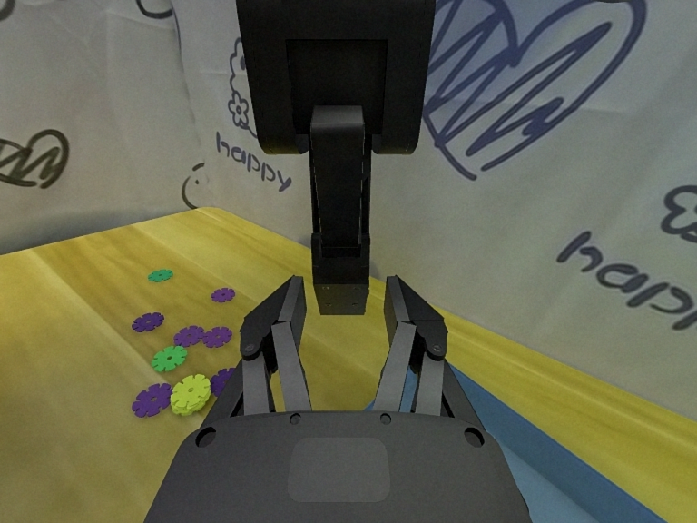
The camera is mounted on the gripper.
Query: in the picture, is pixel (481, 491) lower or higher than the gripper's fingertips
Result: lower
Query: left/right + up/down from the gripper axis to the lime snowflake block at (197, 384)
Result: left 14.6 cm, down 13.5 cm
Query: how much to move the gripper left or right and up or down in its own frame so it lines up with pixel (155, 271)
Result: left 30.1 cm, down 12.4 cm
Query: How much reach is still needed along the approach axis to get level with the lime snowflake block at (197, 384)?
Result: 2.5 cm
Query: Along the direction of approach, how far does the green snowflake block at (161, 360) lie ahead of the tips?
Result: 5.5 cm
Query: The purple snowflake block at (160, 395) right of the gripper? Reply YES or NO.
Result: NO
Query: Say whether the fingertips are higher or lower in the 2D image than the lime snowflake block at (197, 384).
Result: higher
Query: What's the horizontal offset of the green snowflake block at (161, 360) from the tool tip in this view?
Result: left 20.1 cm
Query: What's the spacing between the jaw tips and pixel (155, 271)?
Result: 38.7 cm
